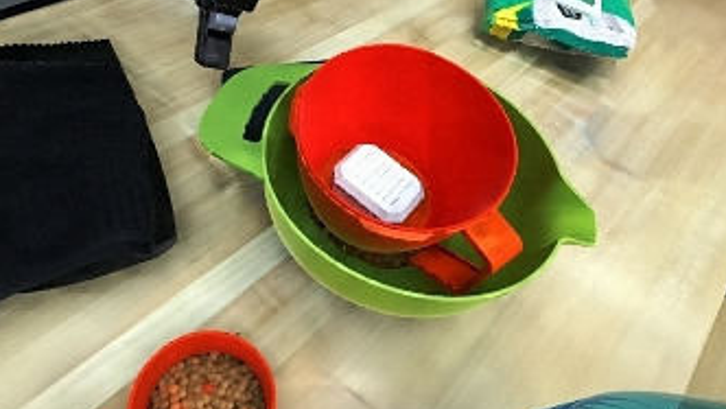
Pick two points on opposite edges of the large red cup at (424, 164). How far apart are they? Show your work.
Physical size ≈ 13.5 cm
Opposite edges: (293, 100), (500, 201)
Apparent size = sqrt((500 - 293)^2 + (201 - 100)^2) = 230 px
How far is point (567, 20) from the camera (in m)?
0.483
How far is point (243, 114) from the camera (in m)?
0.269
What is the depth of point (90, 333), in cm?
26.5
